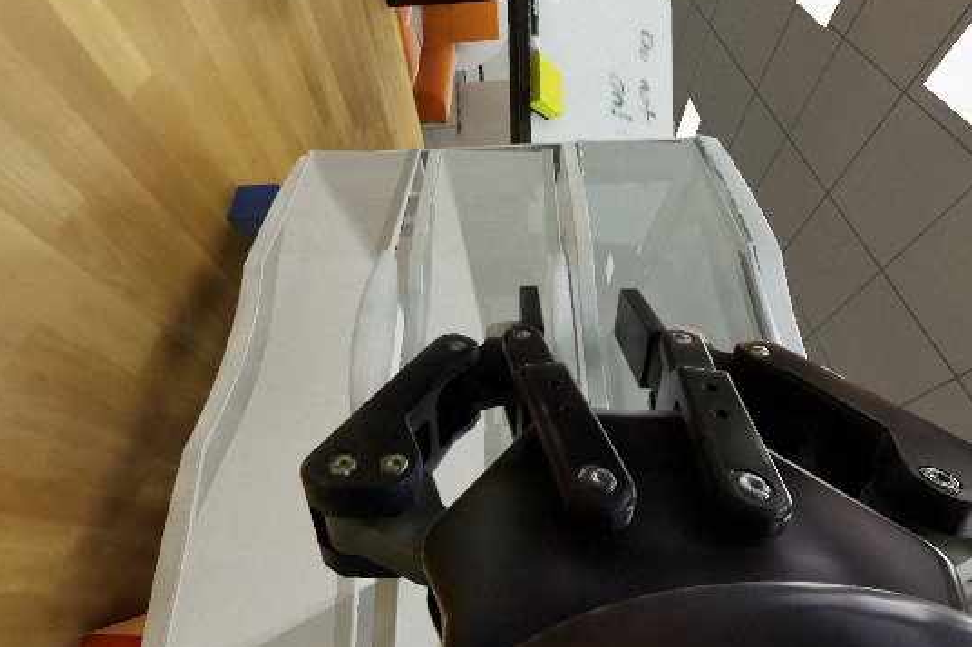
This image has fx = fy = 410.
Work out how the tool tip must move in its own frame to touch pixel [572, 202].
Right 0.3 centimeters, up 3.2 centimeters, forward 5.5 centimeters.

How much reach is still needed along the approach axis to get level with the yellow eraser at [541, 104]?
33.2 centimeters.

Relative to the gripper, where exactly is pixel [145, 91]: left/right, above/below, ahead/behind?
Left 21.5 centimeters, up 8.2 centimeters, forward 7.6 centimeters.

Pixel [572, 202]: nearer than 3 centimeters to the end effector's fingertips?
No.

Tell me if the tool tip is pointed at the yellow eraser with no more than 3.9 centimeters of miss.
No.

